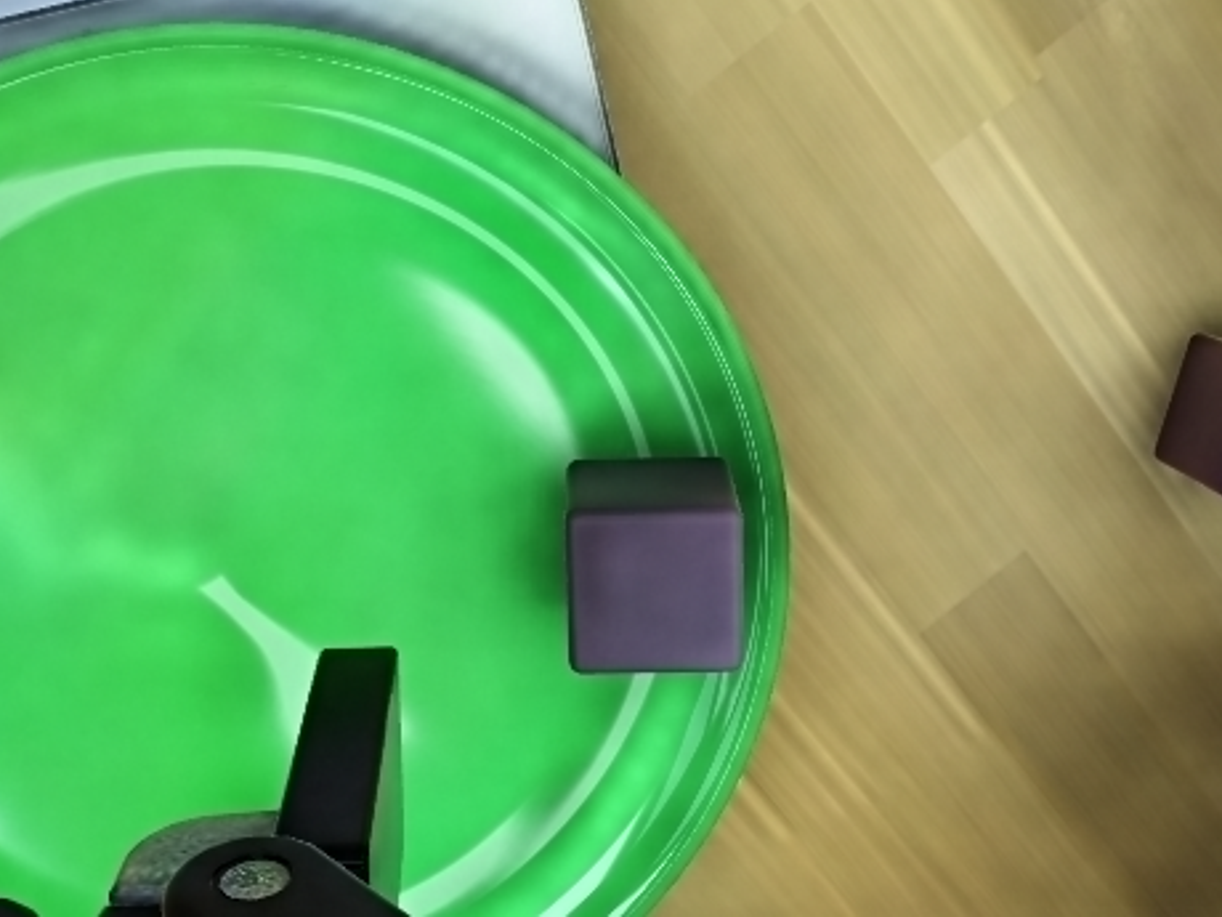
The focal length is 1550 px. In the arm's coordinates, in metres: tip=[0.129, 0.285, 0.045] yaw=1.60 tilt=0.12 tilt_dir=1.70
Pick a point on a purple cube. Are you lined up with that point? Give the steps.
Purple cube: pixel (689, 591)
Going straight down, the gripper lands at: (645, 440)
Gap right in the image ≈ 0.001 m
Gap up in the image ≈ -0.014 m
Image right, in the arm's axes = (cos(yaw), sin(yaw)) = (cos(1.60), sin(1.60)) = (-0.029, 1.000)
Image up, in the arm's axes = (-sin(yaw), cos(yaw)) = (-1.000, -0.029)
Move = gap right × image right + gap up × image up = 0.001 × (-0.029, 1.000) + (-0.014) × (-1.000, -0.029) = (0.014, 0.001) m
Goal = tip + move = (0.129, 0.285) + (0.014, 0.001) = (0.143, 0.286) m
Length of the move = √(0.014² + 0.001²) = 0.014 m
Lined up (within 0.02 m)? 0.014 < 0.02, so yes
